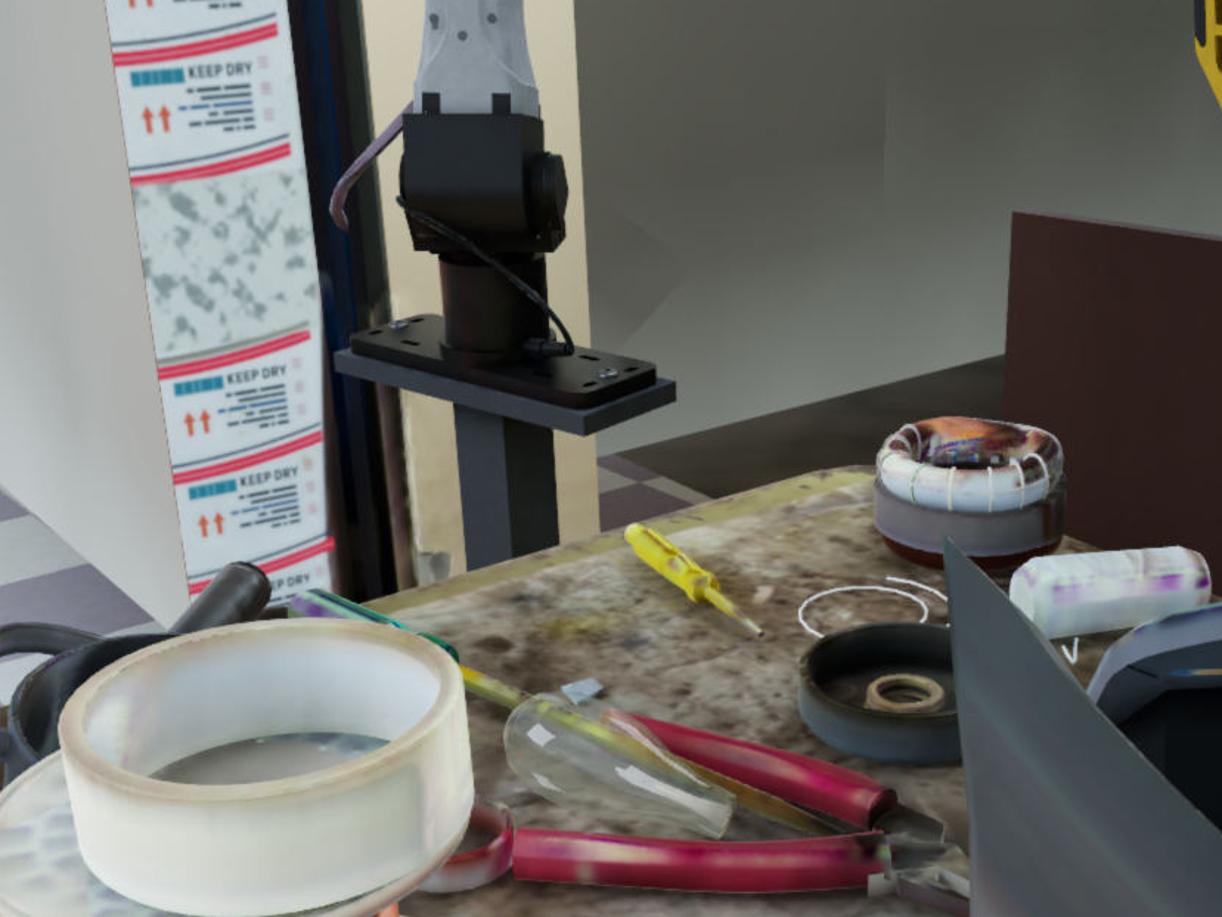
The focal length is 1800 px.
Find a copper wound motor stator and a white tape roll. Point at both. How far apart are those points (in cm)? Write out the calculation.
Copper wound motor stator: at (933, 489), depth ≈ 77.9 cm
White tape roll: at (247, 685), depth ≈ 48.6 cm
Gap across the image ≈ 23.0 cm
Depth gap = 77.9 − 48.6 = 29.3 cm
Distance = √(gap across the image² + depth gap²) = √(23.0² + 29.3²) = 37.2 cm
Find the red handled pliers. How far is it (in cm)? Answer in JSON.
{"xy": [754, 867], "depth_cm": 56.1}
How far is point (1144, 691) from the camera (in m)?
0.584
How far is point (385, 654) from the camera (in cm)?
47.8
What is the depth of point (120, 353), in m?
2.523
